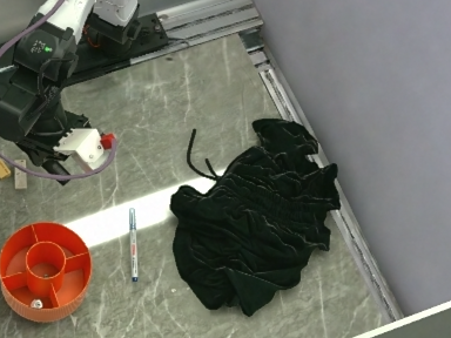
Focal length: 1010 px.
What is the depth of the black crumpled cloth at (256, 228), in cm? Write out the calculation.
Real size ≈ 28.9 cm
Opposite edges: (250, 146), (263, 306)
Size in pixels = sqrt((263 - 250)^2 + (306 - 146)^2) = 161 px
Distance from the camera = focal length * real size / size in pixels = 1010 * 28.9 / 161 = 181.3 cm
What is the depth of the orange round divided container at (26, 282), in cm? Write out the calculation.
Real size ≈ 16.1 cm
Opposite edges: (45, 222), (45, 321)
Size in pixels = 321 - 222 = 99 px
Distance from the camera = focal length * real size / size in pixels = 1010 * 16.1 / 99 = 164.3 cm
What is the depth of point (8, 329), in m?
1.67
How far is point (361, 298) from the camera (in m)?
1.76
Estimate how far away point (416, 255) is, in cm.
167.1
